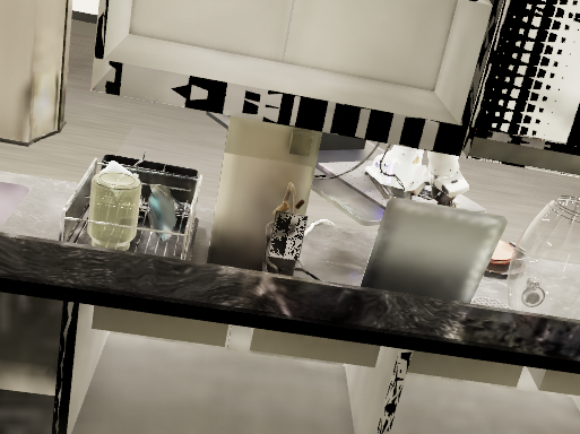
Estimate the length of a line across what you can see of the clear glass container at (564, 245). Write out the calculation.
Actual size ≈ 31.3 cm
Opposite edges: (553, 316), (572, 195)
Size in the image = sqrt((572 - 553)^2 + (316 - 195)^2) = 122 px
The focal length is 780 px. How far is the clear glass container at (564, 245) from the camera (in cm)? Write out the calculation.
Depth = focal length * actual size / size in the image = 780 * 31.3 / 122 = 200.1 cm
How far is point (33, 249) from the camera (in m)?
1.743
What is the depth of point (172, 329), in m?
1.964
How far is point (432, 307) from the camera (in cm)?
186.8
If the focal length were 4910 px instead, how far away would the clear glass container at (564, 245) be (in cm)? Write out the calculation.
Depth = focal length * actual size / size in the image = 4910 * 31.3 / 122 = 1259.7 cm
